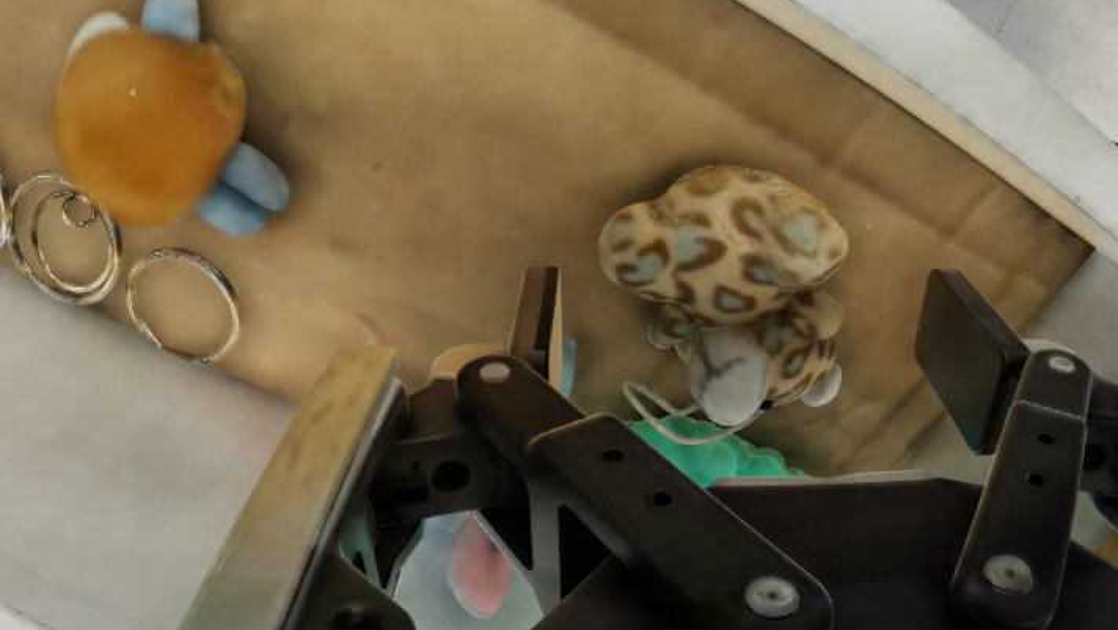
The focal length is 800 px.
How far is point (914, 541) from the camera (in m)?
0.084
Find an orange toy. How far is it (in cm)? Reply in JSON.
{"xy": [110, 118], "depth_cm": 13.9}
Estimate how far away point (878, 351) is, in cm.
20.1
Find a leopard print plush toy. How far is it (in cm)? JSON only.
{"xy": [771, 238], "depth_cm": 15.0}
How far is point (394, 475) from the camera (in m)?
0.109
